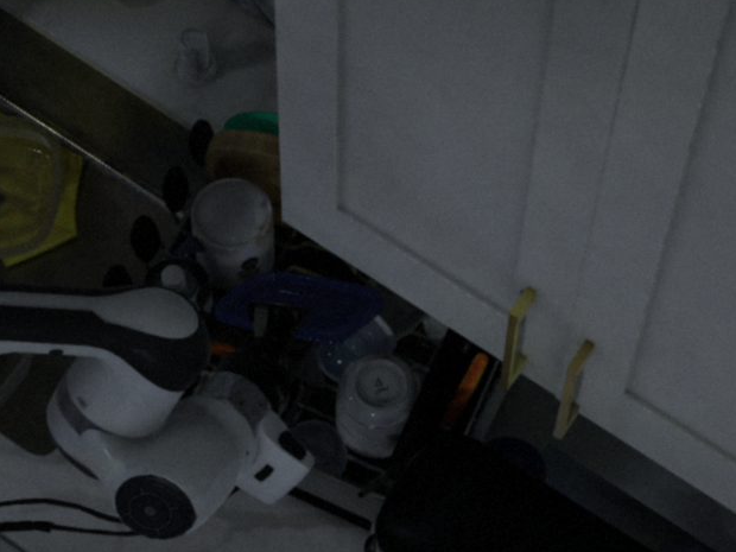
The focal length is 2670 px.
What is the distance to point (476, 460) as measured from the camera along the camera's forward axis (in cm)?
243.7

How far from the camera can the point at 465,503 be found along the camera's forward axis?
2.418 metres

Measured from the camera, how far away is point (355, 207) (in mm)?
2307

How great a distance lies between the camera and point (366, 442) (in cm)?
261.2

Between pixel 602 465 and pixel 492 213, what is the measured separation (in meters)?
0.629

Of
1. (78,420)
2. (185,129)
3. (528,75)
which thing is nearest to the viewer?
(528,75)

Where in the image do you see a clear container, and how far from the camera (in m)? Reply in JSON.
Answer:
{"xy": [16, 175], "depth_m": 3.087}

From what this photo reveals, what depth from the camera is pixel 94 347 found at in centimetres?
224.8

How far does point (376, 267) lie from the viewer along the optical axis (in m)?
2.364

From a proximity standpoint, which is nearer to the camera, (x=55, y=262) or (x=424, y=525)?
(x=424, y=525)

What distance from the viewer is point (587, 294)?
2141mm

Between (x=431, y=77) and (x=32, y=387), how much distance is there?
109.1 centimetres

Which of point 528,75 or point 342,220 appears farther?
point 342,220

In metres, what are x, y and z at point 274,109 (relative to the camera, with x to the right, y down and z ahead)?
(-0.101, -0.179, 2.887)

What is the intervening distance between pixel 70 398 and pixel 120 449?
0.210ft

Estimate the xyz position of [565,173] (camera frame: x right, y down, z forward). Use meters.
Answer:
(0.148, -0.077, 2.004)

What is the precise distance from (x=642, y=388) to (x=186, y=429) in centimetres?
39.9

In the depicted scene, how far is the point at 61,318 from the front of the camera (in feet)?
7.338
